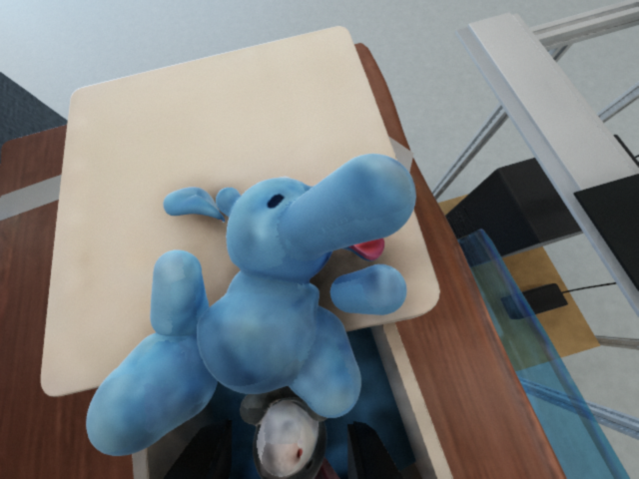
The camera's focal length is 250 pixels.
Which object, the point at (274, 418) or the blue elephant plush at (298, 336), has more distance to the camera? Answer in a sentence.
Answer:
The point at (274, 418) lies farther out.
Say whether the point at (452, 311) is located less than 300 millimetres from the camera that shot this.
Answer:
yes
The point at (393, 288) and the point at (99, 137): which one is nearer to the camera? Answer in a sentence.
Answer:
That's the point at (393, 288).
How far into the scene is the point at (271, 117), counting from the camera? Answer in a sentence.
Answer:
That's 116 millimetres.
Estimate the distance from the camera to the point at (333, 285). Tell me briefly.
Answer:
About 71 millimetres from the camera.
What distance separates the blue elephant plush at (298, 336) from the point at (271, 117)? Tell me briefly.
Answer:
Just about 100 millimetres.
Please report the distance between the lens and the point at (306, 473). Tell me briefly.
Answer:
98 millimetres, roughly.
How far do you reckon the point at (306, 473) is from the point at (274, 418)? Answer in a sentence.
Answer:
They're about 26 millimetres apart.
